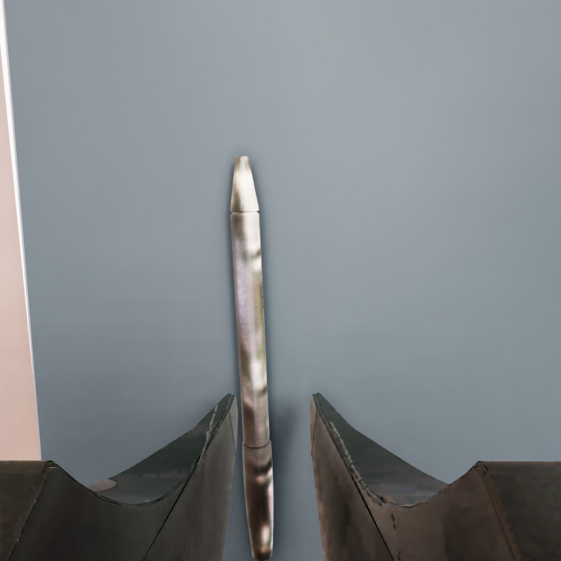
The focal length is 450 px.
Is the gap between the camera and the pen at [260, 531] smaller than 9.7 centimeters? Answer: no
please estimate depth for pixel [305, 363]
Report lengths in centimeters. Digits only. Answer: 16.2
Could you check which is nearer to the camera, pixel [526, 4] or pixel [160, 485]? Answer: pixel [160, 485]
what depth is pixel [255, 50] at
Report lengths in centimeters. Digits only. Answer: 14.3
How far into the scene is pixel [411, 166], counting from the camera? Report lengths in centimeters. Digits only. Answer: 15.2
